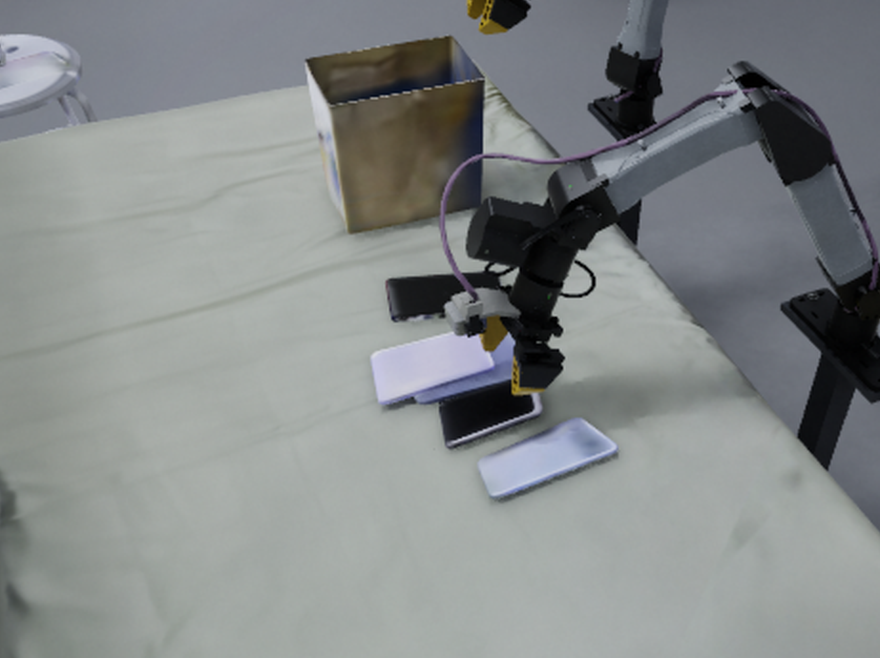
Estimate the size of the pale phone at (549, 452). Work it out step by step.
Real size ≈ 16.5 cm
Edges: (483, 478), (602, 433)
Size in pixels = √((602 − 483)² + (478 − 433)²) = 127 px
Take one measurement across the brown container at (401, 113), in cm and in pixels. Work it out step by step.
Real size ≈ 26.6 cm
Edges: (390, 46), (420, 219)
Size in pixels = √((420 − 390)² + (219 − 46)²) = 176 px
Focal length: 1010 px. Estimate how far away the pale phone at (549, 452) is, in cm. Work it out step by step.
Distance from the camera = focal length × real size / size in pixels = 1010 × 16.5 / 127 = 131.2 cm
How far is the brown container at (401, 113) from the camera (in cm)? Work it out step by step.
Distance from the camera = focal length × real size / size in pixels = 1010 × 26.6 / 176 = 152.6 cm
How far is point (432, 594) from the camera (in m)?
1.106
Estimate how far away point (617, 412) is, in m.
1.311
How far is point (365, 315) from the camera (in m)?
1.433
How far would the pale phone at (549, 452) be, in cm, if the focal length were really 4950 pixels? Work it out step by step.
Distance from the camera = focal length × real size / size in pixels = 4950 × 16.5 / 127 = 643.1 cm
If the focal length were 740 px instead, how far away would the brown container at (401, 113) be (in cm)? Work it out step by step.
Distance from the camera = focal length × real size / size in pixels = 740 × 26.6 / 176 = 111.8 cm
